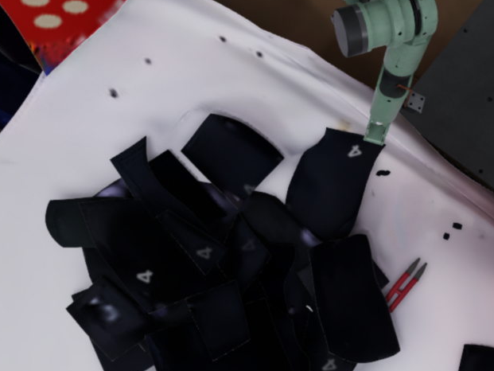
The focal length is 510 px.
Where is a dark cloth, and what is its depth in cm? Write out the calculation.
Location: (350, 162)
Edges: (310, 232), (350, 132)
Size in pixels = √((350 - 310)² + (232 - 132)²) = 108 px
True size ≈ 21.0 cm
Distance from the camera = focal length × true size / size in pixels = 510 × 21.0 / 108 = 99.2 cm
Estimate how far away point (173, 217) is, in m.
0.95
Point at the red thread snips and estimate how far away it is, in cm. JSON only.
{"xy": [410, 285], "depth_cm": 95.0}
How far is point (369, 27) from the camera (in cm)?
55.1
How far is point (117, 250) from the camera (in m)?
0.93
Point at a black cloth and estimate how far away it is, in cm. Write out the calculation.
Location: (363, 308)
Edges: (333, 240), (368, 362)
Size in pixels = √((368 - 333)² + (362 - 240)²) = 127 px
True size ≈ 22.1 cm
Distance from the camera = focal length × true size / size in pixels = 510 × 22.1 / 127 = 88.7 cm
